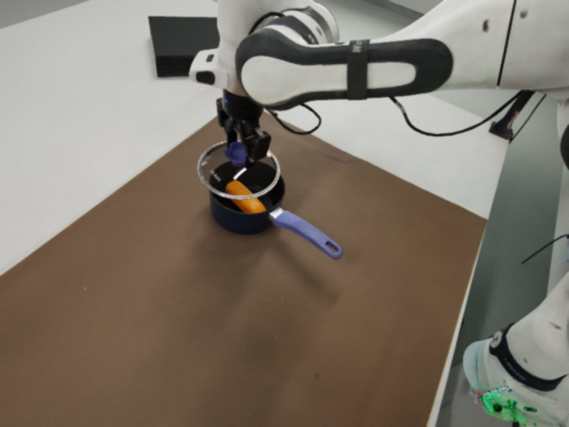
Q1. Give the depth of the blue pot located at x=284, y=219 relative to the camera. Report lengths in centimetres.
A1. around 79.6 centimetres

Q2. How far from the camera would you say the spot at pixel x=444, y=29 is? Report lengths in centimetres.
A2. around 39.6 centimetres

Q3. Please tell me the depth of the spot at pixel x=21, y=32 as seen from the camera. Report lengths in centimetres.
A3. around 124.7 centimetres

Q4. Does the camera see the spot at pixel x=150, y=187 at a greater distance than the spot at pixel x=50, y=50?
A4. no

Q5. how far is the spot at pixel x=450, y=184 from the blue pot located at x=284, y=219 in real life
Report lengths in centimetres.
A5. around 55.8 centimetres

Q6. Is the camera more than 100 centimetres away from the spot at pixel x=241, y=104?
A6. no

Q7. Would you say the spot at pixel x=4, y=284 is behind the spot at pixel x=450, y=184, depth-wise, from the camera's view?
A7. no

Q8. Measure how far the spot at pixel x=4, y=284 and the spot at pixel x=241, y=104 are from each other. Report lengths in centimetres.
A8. around 55.2 centimetres

